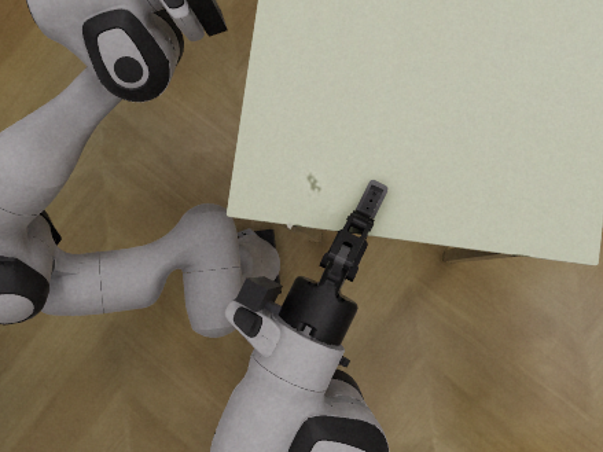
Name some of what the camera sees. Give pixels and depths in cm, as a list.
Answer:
- pale green table [469, 142]: 51.0 cm

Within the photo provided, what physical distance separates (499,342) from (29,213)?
3.492 ft

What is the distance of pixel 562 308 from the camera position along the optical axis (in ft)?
3.92

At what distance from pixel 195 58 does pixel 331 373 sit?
3.618 feet

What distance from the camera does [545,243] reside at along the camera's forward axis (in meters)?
0.49

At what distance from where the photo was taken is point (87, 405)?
1.35m

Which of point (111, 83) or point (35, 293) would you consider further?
point (35, 293)

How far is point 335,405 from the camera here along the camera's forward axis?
0.52m

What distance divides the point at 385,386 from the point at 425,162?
2.883 ft

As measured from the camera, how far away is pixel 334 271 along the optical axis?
1.582 feet

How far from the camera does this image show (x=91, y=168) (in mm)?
1387

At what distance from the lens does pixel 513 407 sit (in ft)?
3.94

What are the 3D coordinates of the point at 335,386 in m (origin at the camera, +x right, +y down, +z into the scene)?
(0.042, 0.189, 0.575)

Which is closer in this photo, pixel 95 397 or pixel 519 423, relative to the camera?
pixel 519 423

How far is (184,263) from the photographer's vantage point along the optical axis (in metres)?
0.90

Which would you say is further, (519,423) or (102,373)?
(102,373)

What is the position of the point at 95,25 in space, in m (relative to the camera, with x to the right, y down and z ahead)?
(-0.231, -0.226, 0.560)

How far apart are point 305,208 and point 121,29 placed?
292 millimetres
